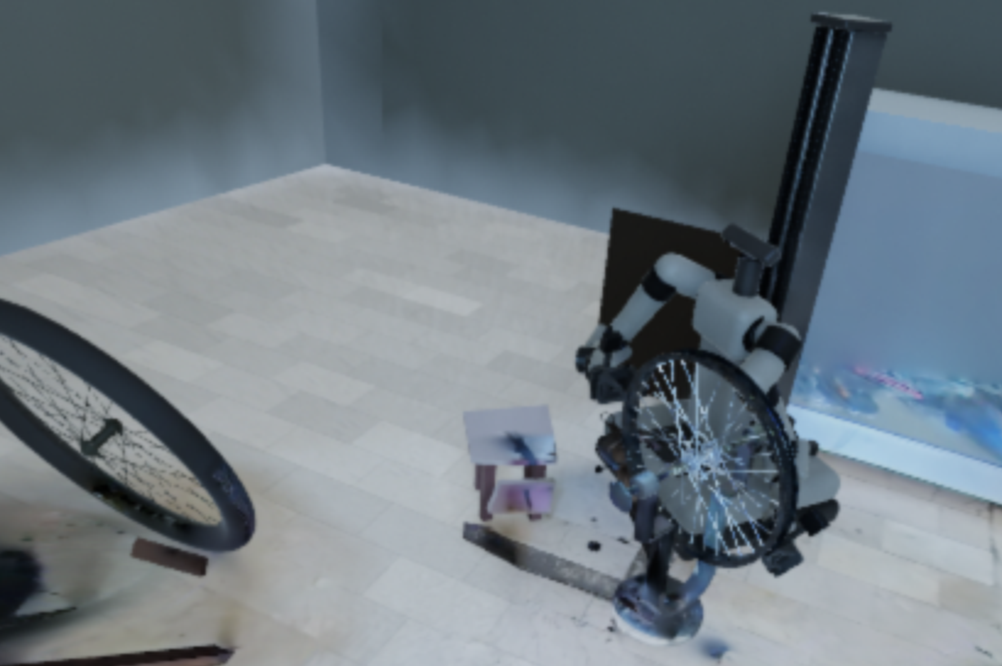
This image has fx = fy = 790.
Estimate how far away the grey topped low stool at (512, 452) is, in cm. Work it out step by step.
Physical size ~ 27.6 cm
Edge pixels: (506, 409), (521, 513)
Size in the image = sqrt((521 - 506)**2 + (513 - 409)**2) = 105 px
Depth = focal length * physical size / size in the image = 790 * 27.6 / 105 = 207.7 cm
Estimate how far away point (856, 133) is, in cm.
171.4
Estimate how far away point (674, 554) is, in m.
1.962
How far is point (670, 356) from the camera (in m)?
1.471
